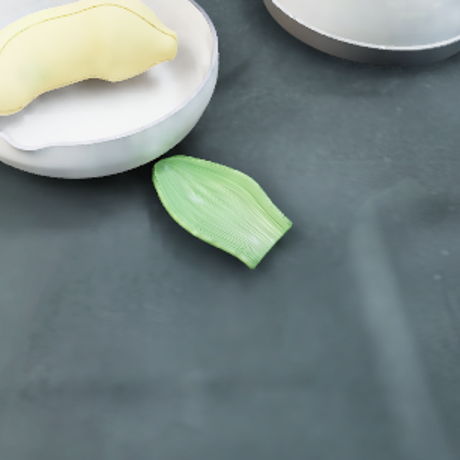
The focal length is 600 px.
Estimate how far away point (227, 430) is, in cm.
18.4
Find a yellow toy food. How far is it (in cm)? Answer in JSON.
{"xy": [50, 62], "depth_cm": 25.2}
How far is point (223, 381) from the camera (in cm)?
19.4
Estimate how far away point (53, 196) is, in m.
0.239
